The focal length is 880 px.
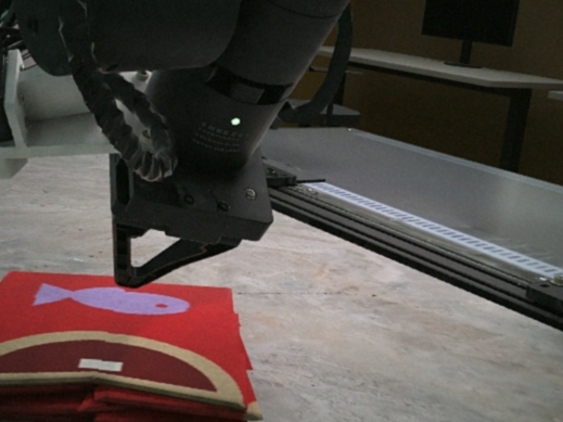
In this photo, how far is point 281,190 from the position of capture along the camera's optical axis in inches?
43.23

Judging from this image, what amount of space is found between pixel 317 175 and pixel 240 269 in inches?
17.75

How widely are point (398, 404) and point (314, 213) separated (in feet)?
1.563

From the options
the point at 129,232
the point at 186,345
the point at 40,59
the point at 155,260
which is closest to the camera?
the point at 40,59

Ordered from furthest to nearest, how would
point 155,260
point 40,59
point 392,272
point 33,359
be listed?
point 392,272, point 33,359, point 155,260, point 40,59

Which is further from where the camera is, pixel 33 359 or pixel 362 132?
pixel 362 132

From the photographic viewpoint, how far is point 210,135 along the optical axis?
0.369 m

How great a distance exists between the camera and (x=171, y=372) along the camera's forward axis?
0.497 metres

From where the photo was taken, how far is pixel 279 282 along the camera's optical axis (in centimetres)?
74.3

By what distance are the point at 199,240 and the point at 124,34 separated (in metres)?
0.125

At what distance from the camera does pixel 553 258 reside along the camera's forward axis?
904mm

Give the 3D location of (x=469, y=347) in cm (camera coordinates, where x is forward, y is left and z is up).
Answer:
(64.5, -13.8, -10.0)

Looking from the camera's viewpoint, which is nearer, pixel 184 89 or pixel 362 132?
pixel 184 89

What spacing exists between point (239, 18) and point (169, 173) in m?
0.068

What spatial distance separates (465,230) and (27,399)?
0.619 m

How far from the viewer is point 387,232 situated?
3.117 feet

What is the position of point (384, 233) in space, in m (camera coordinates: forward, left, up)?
(0.940, -0.110, -0.024)

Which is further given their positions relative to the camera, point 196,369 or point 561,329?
point 561,329

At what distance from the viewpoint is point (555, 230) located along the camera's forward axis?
3.374 feet

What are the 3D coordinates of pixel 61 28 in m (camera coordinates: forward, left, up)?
(0.253, 0.064, 0.053)

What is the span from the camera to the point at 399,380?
57.6 centimetres

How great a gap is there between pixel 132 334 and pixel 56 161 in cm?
62.6

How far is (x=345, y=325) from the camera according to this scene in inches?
26.02
